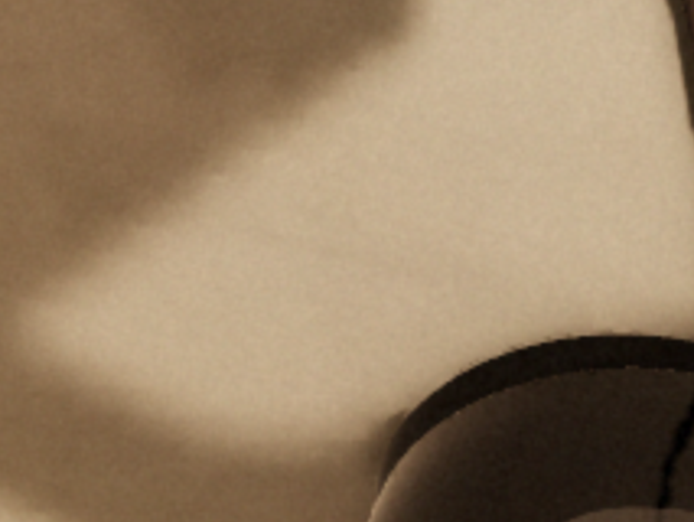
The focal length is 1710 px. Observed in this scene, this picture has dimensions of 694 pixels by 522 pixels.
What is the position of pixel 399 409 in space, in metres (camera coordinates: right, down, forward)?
(0.015, 0.042, 0.494)

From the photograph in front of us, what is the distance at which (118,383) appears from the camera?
49.9 centimetres

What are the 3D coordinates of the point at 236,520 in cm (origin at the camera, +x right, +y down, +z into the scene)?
(-3.4, 7.9, 53.0)

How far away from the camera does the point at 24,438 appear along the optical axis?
1.698 feet

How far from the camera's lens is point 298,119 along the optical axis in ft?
1.426

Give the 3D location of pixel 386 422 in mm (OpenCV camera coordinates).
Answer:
(11, 46, 498)

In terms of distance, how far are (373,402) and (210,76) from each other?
116 millimetres

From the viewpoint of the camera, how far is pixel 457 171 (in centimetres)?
44.0

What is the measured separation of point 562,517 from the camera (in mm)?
413

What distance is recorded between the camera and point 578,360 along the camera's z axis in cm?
46.2

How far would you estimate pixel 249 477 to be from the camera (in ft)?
1.699

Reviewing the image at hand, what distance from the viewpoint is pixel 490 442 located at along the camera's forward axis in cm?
44.4

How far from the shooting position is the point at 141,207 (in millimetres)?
457
